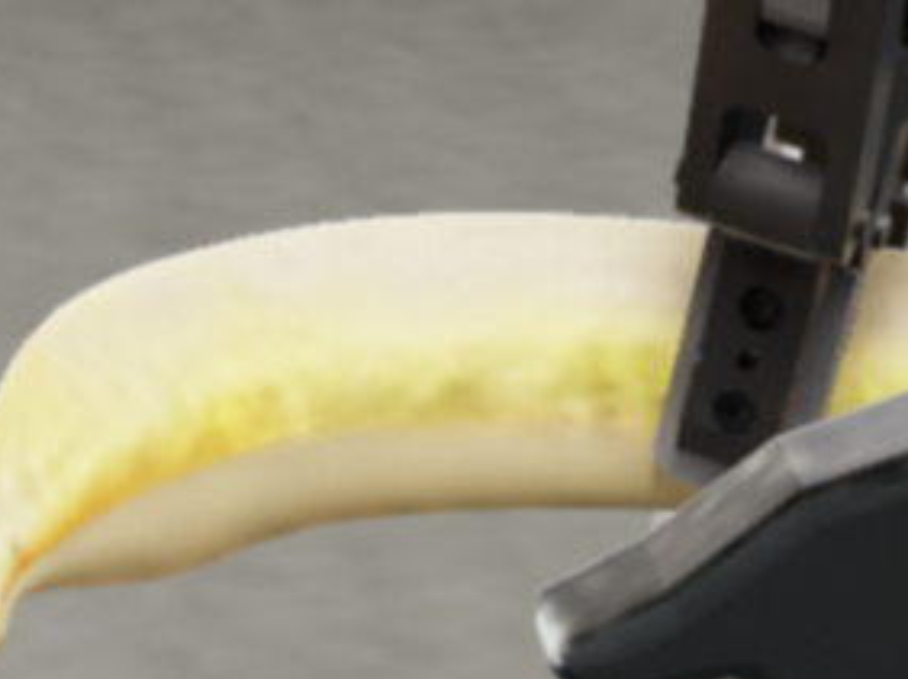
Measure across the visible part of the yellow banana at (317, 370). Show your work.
True span ≈ 4.3 cm
Edge pixels: (288, 228), (349, 521)
Apparent span = √((349 - 288)² + (521 - 228)²) = 299 px
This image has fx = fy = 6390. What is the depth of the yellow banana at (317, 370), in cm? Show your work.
Distance = focal length · true span / apparent span = 6390 · 4.3 / 299 = 91.9 cm
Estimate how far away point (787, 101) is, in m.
0.845
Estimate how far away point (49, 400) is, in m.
0.879
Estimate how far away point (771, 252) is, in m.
0.878
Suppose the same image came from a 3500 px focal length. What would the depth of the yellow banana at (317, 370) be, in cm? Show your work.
Distance = focal length · true span / apparent span = 3500 · 4.3 / 299 = 50.3 cm
